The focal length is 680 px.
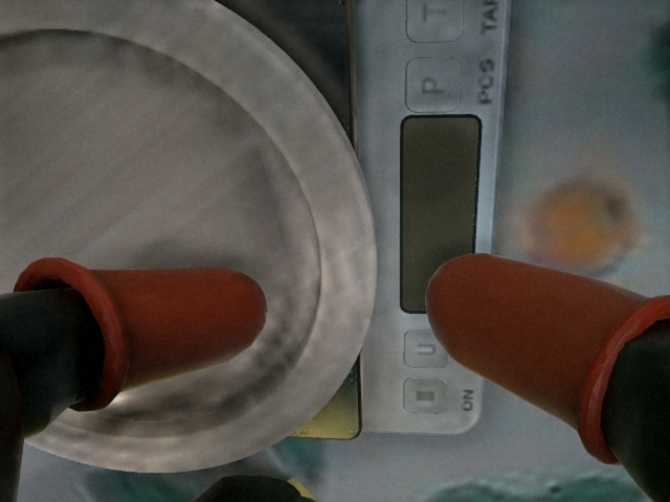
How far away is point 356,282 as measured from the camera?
0.403ft

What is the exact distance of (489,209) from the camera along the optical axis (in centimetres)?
13.3

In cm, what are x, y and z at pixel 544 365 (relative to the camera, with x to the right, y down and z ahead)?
(2.7, 1.5, 8.9)

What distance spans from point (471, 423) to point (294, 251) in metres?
0.062

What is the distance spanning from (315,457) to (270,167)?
0.295 ft

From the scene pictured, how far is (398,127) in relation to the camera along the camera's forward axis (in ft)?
0.419

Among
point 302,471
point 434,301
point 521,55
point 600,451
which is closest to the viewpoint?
point 600,451

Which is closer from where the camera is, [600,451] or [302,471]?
[600,451]

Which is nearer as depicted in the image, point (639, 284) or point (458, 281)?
point (458, 281)

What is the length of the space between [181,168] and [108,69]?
2.1 centimetres

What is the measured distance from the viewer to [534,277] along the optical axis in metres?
0.094

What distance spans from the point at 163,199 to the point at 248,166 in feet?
0.058

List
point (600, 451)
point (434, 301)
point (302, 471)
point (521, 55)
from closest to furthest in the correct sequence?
point (600, 451), point (434, 301), point (521, 55), point (302, 471)

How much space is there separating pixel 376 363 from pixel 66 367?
83 mm

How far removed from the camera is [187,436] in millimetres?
143

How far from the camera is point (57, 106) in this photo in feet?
0.394

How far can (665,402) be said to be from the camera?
0.233 ft

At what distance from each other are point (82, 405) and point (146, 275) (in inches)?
0.76

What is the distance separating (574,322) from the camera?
3.40 inches

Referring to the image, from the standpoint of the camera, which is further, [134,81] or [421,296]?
[421,296]

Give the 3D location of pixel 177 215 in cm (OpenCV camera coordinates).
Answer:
(-2.9, -0.7, 12.7)

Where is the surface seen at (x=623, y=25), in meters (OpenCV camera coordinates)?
(0.053, -0.041, 0.125)

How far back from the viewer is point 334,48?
4.55 inches
